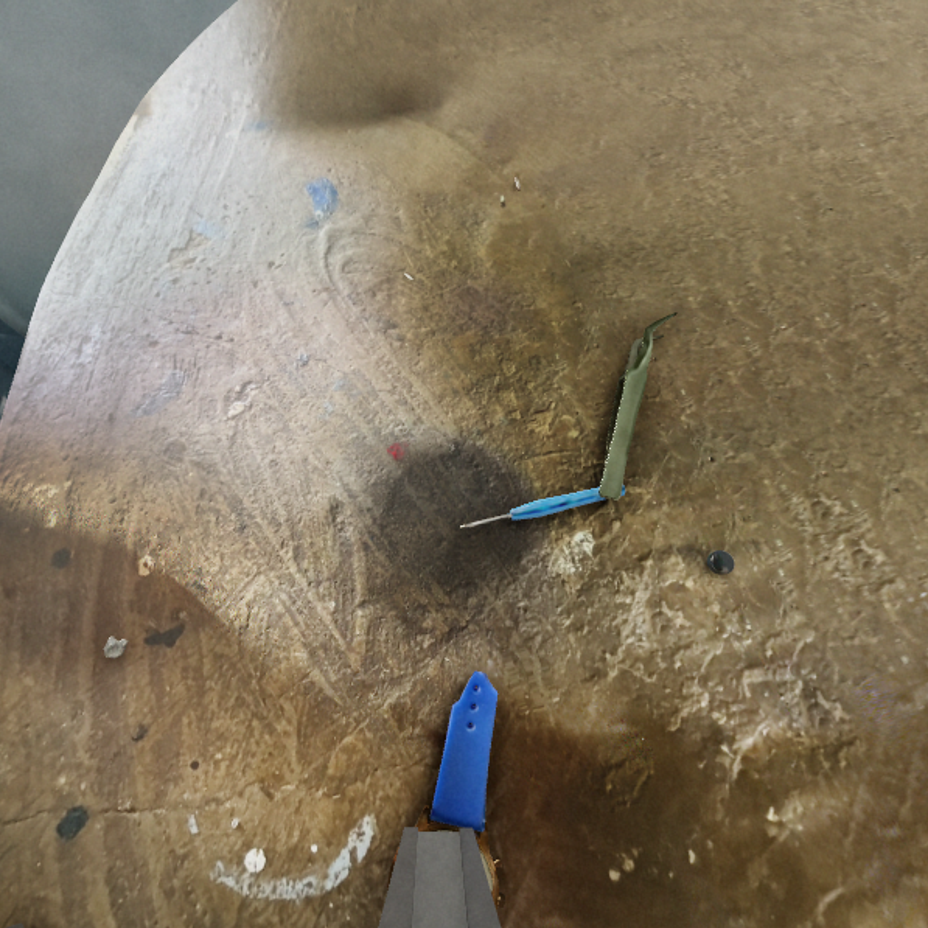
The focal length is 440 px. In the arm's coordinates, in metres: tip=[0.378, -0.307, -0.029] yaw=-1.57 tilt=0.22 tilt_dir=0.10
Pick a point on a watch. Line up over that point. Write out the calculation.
Watch: pixel (470, 767)
Spot straight below the gripper: (439, 852)
Error right in the picture ≈ 0.012 m
Error up in the picture ≈ 0.026 m
Picture right, in the arm's axes = (cos(yaw), sin(yaw)) = (cos(-1.57), sin(-1.57)) = (0.001, -1.000)
Picture up, in the arm's axes = (-sin(yaw), cos(yaw)) = (1.000, 0.001)
Move = error right × picture right + error up × picture up = 0.012 × (0.001, -1.000) + 0.026 × (1.000, 0.001) = (0.026, -0.012) m
Target = tip + move = (0.378, -0.307) + (0.026, -0.012) = (0.404, -0.319) m
Distance to move = √(0.026² + (-0.012)²) = 0.029 m
Lined up to begin with (within 0.02 m)? 0.029 ≥ 0.02, so no
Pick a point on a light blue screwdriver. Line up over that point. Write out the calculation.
Light blue screwdriver: pixel (588, 498)
Spot straight below the gripper: (439, 852)
Error right in the picture ≈ 0.069 m
Error up in the picture ≈ 0.135 m
Picture right, in the arm's axes = (cos(yaw), sin(yaw)) = (cos(-1.57), sin(-1.57)) = (0.001, -1.000)
Picture up, in the arm's axes = (-sin(yaw), cos(yaw)) = (1.000, 0.001)
Move = error right × picture right + error up × picture up = 0.069 × (0.001, -1.000) + 0.135 × (1.000, 0.001) = (0.135, -0.069) m
Target = tip + move = (0.378, -0.307) + (0.135, -0.069) = (0.513, -0.376) m
Distance to move = √(0.135² + (-0.069)²) = 0.152 m
Lined up to begin with (within 0.02 m)? 0.152 ≥ 0.02, so no
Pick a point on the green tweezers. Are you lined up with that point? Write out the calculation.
Green tweezers: pixel (633, 373)
Spot straight below the gripper: (439, 852)
Error right in the picture ≈ 0.097 m
Error up in the picture ≈ 0.199 m
Picture right, in the arm's axes = (cos(yaw), sin(yaw)) = (cos(-1.57), sin(-1.57)) = (0.001, -1.000)
Picture up, in the arm's axes = (-sin(yaw), cos(yaw)) = (1.000, 0.001)
Move = error right × picture right + error up × picture up = 0.097 × (0.001, -1.000) + 0.199 × (1.000, 0.001) = (0.199, -0.097) m
Target = tip + move = (0.378, -0.307) + (0.199, -0.097) = (0.577, -0.404) m
Distance to move = √(0.199² + (-0.097)²) = 0.221 m
Lined up (within 0.02 m)? 0.221 ≥ 0.02, so no
